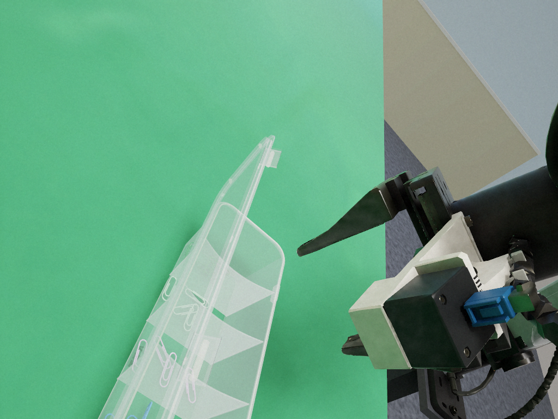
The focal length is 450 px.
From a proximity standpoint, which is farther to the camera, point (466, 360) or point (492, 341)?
point (492, 341)

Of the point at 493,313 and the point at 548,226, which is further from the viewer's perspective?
the point at 548,226

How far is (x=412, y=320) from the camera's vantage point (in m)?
0.17

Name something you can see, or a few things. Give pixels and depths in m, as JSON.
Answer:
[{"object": "clear compartment box", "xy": [228, 300], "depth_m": 0.423}]

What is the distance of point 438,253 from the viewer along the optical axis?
21.3 cm

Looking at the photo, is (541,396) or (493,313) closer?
(493,313)

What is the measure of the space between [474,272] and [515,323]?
1.487 ft

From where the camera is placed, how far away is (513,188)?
24.0 centimetres

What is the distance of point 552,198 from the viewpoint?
0.22m

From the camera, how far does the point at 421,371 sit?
0.64 meters

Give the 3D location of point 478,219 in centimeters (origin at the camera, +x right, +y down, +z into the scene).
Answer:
(10.6, 0.5, 24.1)

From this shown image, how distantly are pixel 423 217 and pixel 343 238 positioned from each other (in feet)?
0.16

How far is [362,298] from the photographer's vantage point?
200 millimetres

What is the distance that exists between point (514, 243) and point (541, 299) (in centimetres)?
6.4

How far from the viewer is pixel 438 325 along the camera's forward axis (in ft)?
0.55

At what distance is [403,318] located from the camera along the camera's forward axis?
0.580ft

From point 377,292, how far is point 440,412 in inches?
19.45

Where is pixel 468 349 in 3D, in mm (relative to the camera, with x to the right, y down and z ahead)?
(70, 52, 169)
